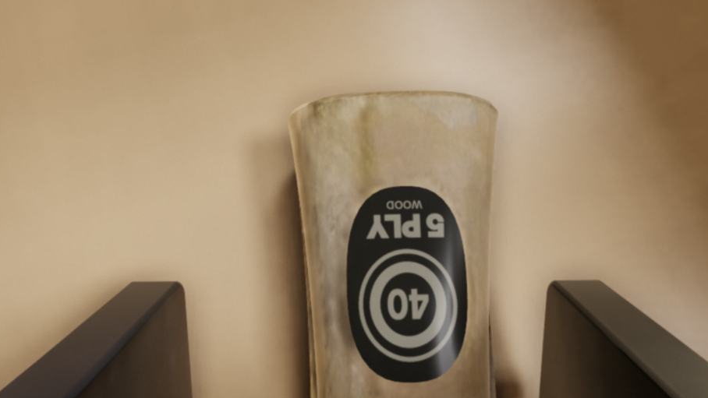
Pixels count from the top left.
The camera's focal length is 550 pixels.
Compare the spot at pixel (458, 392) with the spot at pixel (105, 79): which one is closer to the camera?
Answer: spot at pixel (458, 392)
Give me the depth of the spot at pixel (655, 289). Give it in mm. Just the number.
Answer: 96
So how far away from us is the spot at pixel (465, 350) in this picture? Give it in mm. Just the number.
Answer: 72
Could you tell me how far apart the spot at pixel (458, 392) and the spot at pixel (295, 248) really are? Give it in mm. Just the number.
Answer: 40
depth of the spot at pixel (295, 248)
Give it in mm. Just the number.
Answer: 99
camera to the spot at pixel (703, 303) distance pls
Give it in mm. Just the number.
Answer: 95
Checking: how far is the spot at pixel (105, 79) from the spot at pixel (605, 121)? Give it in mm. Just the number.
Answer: 97
